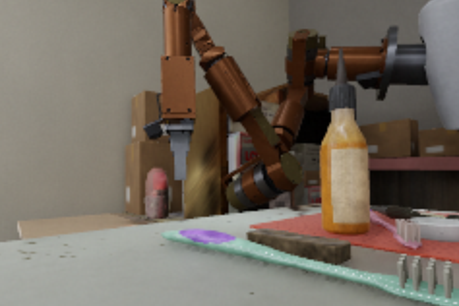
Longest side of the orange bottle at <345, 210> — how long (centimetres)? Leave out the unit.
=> 10.4
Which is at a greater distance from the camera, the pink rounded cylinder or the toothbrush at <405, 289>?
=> pink rounded cylinder
